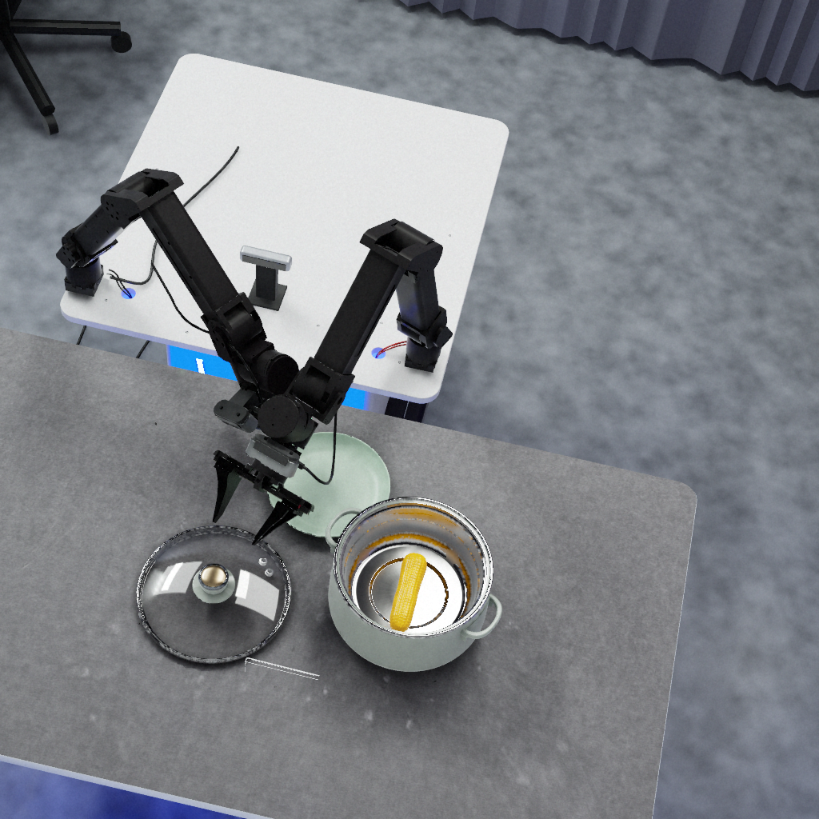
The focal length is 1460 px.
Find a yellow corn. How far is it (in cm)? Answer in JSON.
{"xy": [409, 598], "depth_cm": 218.9}
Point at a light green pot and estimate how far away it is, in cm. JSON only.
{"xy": [414, 527], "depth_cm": 226.7}
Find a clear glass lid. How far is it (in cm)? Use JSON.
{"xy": [220, 584], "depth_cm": 220.0}
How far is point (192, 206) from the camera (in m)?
2.724
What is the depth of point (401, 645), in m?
2.115
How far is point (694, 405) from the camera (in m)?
3.508
